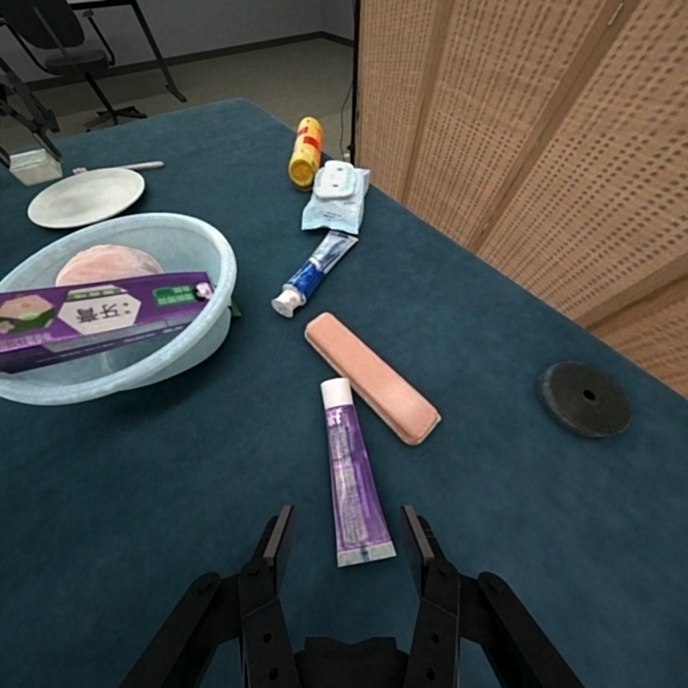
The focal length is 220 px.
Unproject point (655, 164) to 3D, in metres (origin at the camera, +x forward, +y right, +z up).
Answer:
(0.402, 0.579, 0.334)

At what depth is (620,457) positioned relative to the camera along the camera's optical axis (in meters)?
0.235

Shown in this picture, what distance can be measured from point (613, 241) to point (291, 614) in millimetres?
826

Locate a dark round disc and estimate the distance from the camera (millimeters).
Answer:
(592,415), 238 millimeters

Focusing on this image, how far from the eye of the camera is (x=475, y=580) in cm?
9.6

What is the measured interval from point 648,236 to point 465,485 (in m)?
0.614

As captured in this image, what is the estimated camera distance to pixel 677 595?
187 mm

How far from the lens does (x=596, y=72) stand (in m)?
0.476

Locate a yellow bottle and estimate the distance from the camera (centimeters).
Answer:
[304, 162], 42.3 centimeters

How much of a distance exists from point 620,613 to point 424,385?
236 millimetres

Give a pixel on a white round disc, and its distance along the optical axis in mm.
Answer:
(107, 189), 474 mm

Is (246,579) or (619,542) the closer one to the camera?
(246,579)

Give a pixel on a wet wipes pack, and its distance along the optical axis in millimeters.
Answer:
[349,183], 390 millimeters

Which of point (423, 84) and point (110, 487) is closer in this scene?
point (110, 487)

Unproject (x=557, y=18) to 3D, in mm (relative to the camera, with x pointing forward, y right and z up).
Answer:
(500, 494, 752)

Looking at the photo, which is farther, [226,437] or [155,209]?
[155,209]

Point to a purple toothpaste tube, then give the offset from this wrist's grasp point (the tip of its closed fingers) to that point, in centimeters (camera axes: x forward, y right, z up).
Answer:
(359, 546), offset (5.6, 1.1, -7.0)

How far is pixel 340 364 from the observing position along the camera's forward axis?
0.860 ft

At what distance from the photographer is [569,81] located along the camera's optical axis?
522 mm

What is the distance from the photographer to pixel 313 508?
216 millimetres

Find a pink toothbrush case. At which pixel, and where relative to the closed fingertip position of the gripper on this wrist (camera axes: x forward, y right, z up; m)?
(418,418), offset (0.091, 0.077, 0.033)

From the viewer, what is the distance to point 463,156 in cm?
81.0

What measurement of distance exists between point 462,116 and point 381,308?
92.6 cm
